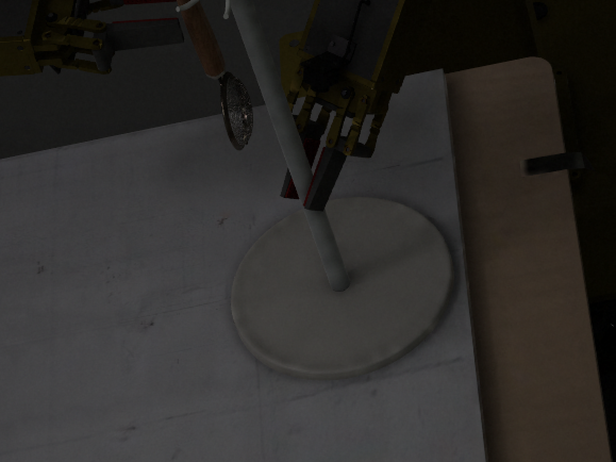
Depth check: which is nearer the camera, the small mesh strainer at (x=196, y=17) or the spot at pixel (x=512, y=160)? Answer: the small mesh strainer at (x=196, y=17)
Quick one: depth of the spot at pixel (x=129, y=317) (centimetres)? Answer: 248 centimetres
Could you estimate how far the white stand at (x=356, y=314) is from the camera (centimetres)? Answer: 240 centimetres
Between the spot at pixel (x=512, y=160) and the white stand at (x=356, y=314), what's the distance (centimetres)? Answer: 24 centimetres
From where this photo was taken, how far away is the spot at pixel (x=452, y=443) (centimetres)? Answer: 229 centimetres
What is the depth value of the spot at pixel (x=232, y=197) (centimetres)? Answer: 255 centimetres
